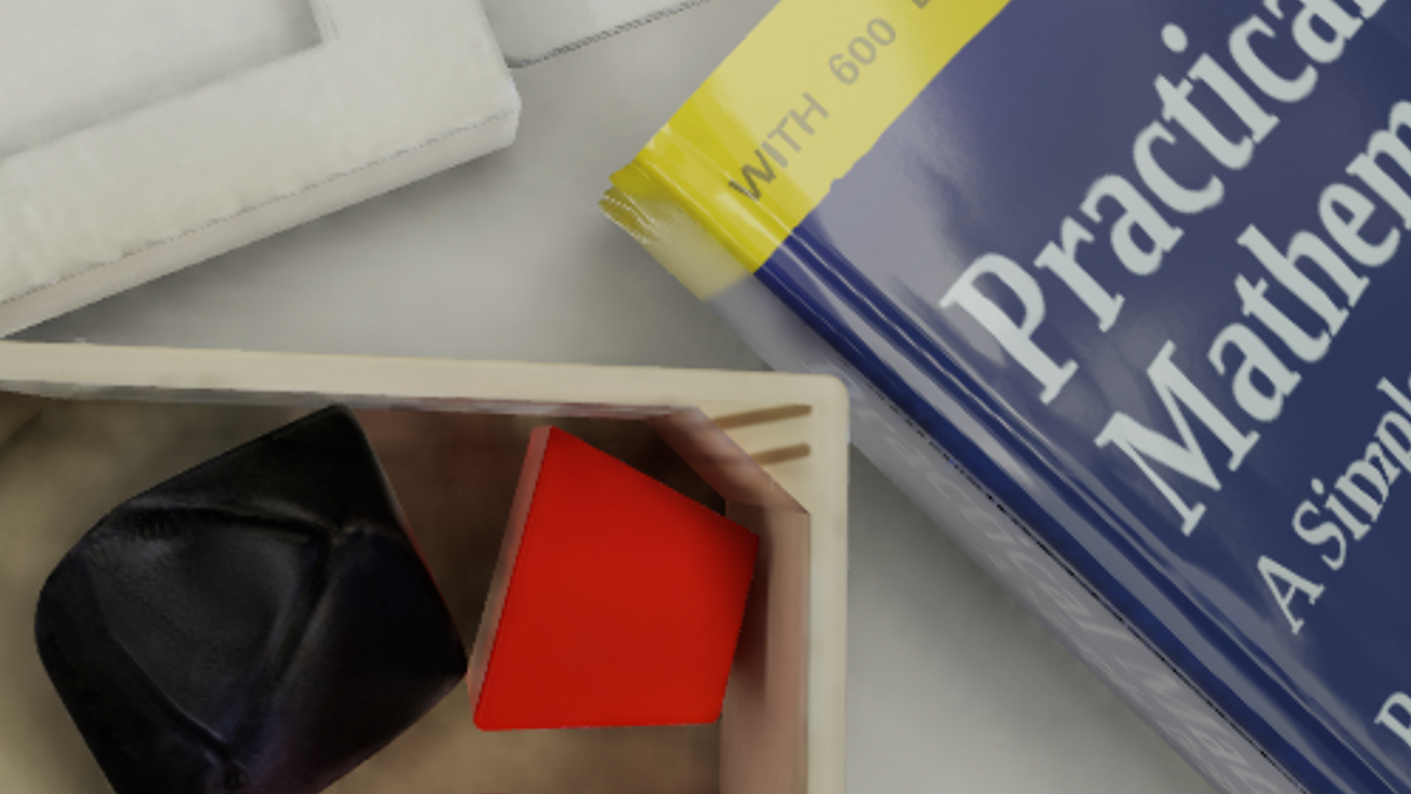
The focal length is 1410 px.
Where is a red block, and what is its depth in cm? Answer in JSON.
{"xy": [582, 594], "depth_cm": 18.7}
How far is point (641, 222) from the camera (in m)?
0.22
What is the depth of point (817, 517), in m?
0.17
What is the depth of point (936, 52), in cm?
19.9
